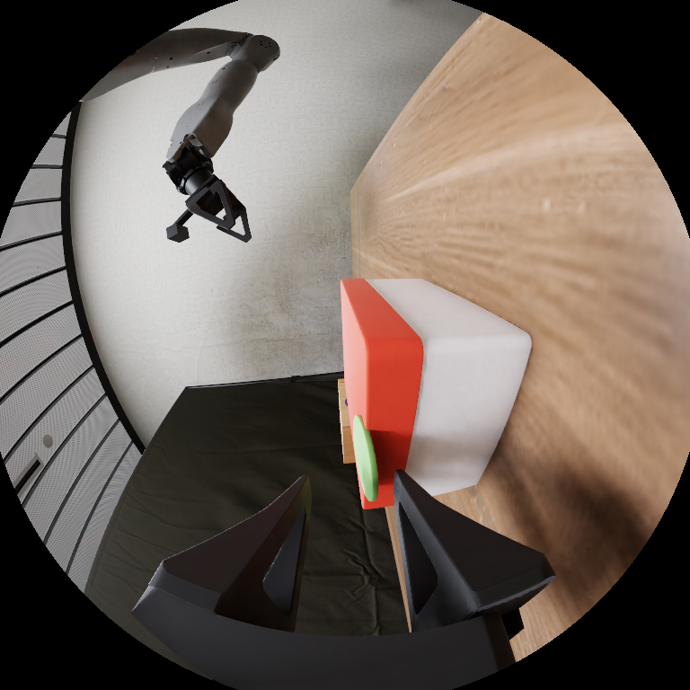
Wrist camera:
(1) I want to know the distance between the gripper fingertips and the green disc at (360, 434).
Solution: Around 23 millimeters
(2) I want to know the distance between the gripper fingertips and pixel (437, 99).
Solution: Around 269 millimeters
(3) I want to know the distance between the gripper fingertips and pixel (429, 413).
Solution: Around 46 millimeters
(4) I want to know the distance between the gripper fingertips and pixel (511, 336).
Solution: Around 97 millimeters
